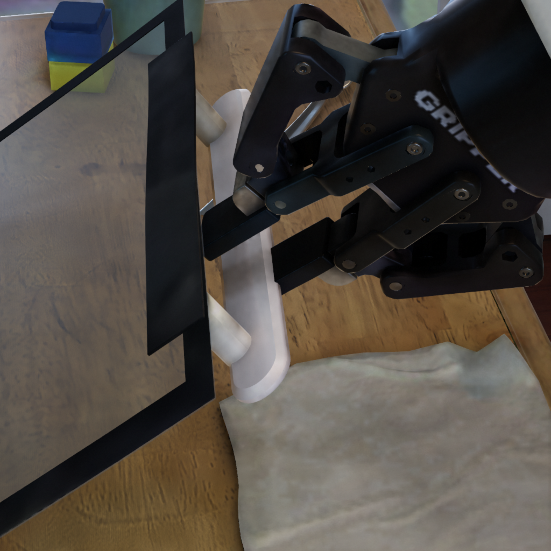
How far into the scene is the blue yellow toy block at (67, 42), counting from the camera? No need to be exact. Write numbers in words.
=> Ninety-two centimetres.
How far into the scene is the spot at pixel (516, 370), counting from the camera? No need to be exact. Write numbers in words.
=> Seventy-two centimetres.
How far into the scene is the spot at pixel (5, 128), counting from the camera? No need to be exact. Write numbers in words.
=> Seventy-seven centimetres.
How far into the scene is the spot at pixel (281, 161), counting from the camera? No need to be exact. Write numbers in words.
=> Fifty-six centimetres.
